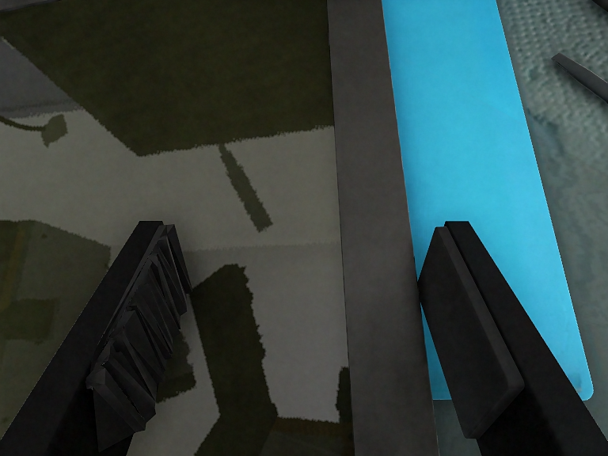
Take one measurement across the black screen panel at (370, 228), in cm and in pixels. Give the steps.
Real size ≈ 2.3 cm
Opposite edges: (340, 232), (410, 224)
Apparent size = √((410 - 340)² + (232 - 224)²) = 70 px
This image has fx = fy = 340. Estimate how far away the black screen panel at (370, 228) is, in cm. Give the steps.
Distance = focal length · real size / apparent size = 340 · 2.3 / 70 = 11.2 cm
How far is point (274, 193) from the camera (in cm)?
12.7
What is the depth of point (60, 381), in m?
0.061
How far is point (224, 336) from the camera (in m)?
0.115
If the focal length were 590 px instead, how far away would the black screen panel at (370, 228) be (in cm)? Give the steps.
Distance = focal length · real size / apparent size = 590 · 2.3 / 70 = 19.4 cm
